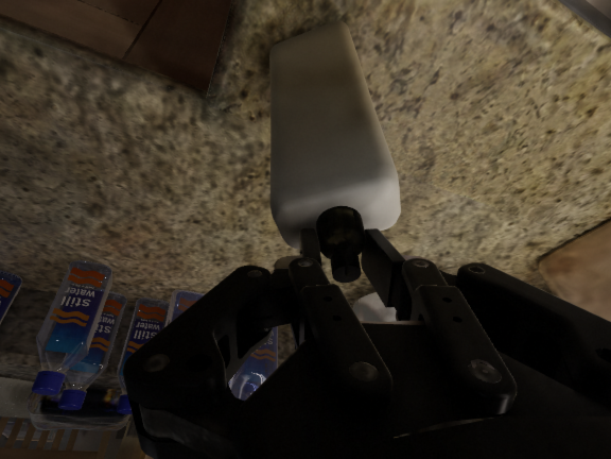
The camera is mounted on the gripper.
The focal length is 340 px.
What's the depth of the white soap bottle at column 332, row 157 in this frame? 17.2 centimetres
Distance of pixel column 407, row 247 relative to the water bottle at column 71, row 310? 47.9 centimetres
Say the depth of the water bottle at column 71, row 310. 43.6 centimetres
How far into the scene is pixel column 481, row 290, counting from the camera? 12.1 centimetres
